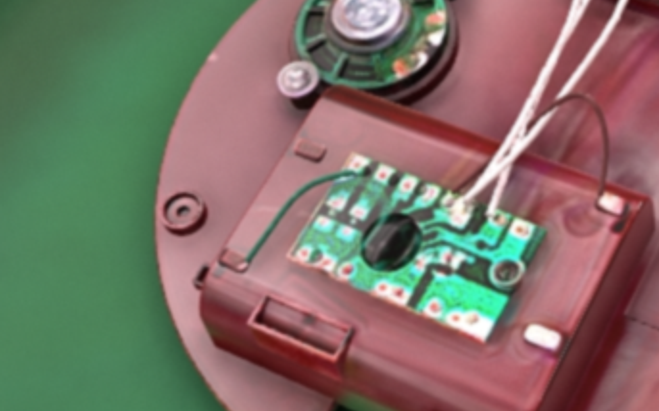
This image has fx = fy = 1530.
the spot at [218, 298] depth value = 243 mm
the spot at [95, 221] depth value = 280 mm
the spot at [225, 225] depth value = 267 mm
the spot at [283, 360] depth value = 243 mm
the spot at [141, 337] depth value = 267 mm
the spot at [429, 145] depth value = 248 mm
